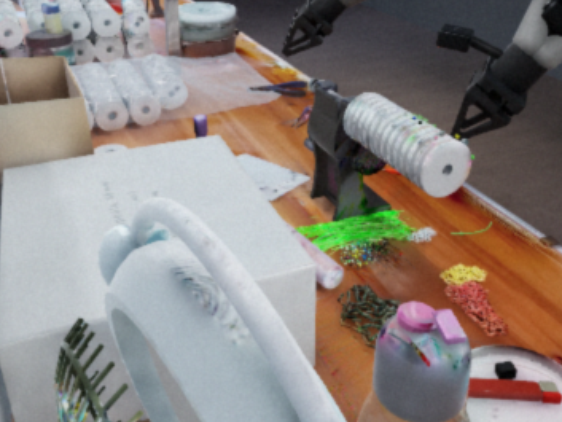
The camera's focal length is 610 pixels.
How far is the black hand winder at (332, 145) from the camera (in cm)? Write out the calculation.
True span: about 17.9 cm
Endpoints: (313, 84), (355, 216)
Apparent span = sqrt((355 - 313)^2 + (216 - 84)^2) = 139 px
Depth = focal length * true span / apparent span = 610 * 17.9 / 139 = 78.6 cm
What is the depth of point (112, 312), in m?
0.338
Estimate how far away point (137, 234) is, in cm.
34.1
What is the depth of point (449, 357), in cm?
37.8
